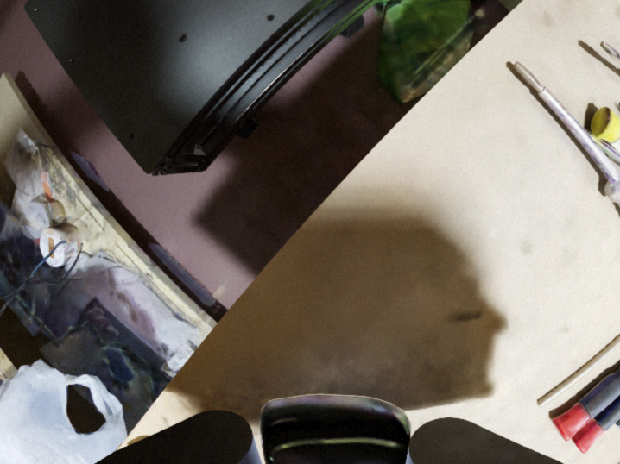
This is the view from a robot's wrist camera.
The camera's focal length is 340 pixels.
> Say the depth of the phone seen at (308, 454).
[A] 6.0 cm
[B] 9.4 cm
[B]
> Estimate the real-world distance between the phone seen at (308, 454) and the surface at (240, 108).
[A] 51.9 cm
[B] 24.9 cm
[A]
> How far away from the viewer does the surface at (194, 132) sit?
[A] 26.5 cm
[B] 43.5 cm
[B]
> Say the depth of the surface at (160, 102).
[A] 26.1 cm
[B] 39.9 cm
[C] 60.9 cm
[B]
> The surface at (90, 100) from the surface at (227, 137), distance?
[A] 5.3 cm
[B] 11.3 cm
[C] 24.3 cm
[C]
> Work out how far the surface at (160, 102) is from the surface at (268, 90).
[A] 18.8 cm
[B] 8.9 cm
[A]
